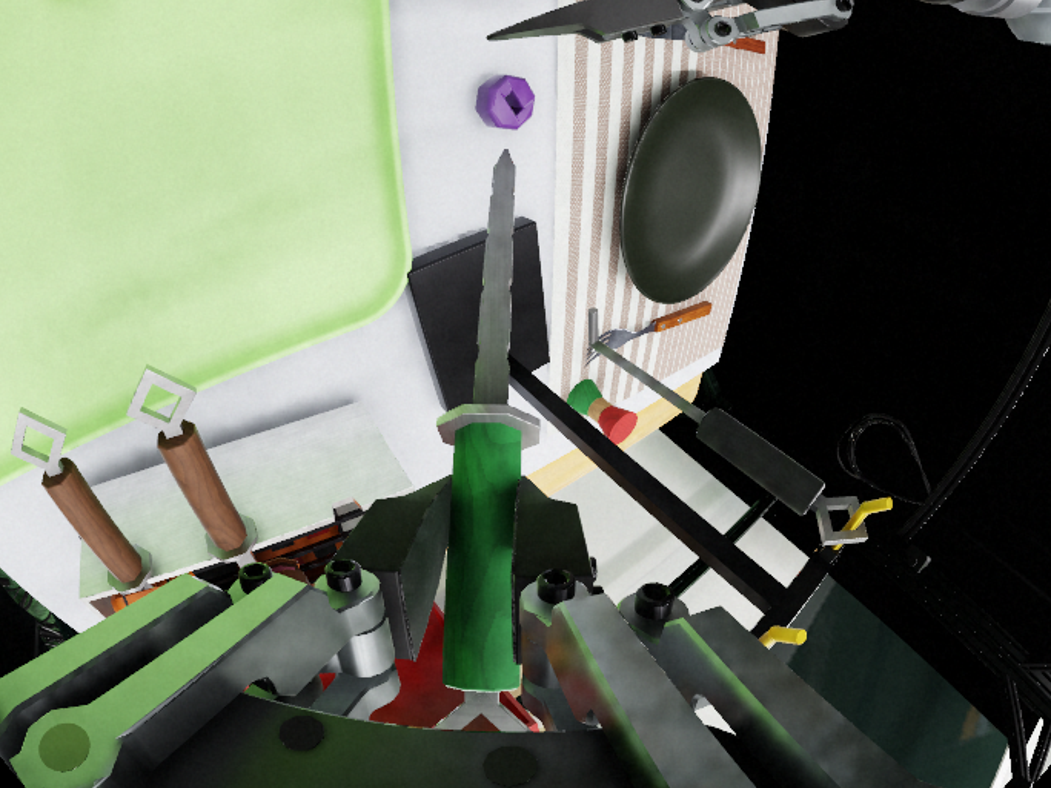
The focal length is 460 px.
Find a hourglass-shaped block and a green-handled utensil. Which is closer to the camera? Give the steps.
Hourglass-shaped block: at (621, 430), depth ≈ 39.2 cm
Green-handled utensil: at (486, 632), depth ≈ 8.9 cm
Compare the depths: 8.9 < 39.2
Answer: green-handled utensil
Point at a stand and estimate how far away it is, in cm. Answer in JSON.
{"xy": [526, 280], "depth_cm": 30.2}
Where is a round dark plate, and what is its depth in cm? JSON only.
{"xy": [684, 248], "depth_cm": 40.7}
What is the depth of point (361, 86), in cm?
19.0
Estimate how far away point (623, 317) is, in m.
0.41
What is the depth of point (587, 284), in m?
0.36
